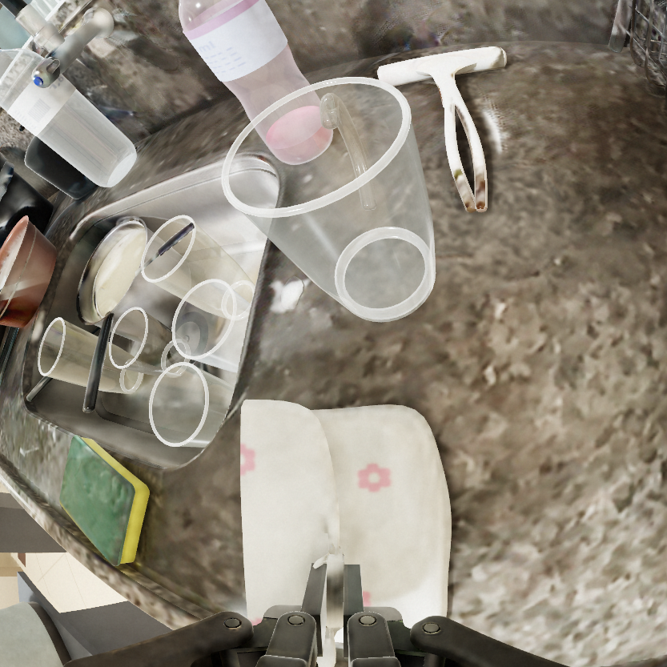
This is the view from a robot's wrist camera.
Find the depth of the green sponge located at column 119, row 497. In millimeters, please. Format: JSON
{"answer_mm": 230}
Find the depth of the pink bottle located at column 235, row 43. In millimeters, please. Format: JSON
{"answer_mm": 185}
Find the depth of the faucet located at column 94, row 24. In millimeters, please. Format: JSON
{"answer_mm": 259}
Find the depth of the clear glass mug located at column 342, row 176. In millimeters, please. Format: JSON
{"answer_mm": 199}
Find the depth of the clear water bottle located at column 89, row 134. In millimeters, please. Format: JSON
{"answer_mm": 377}
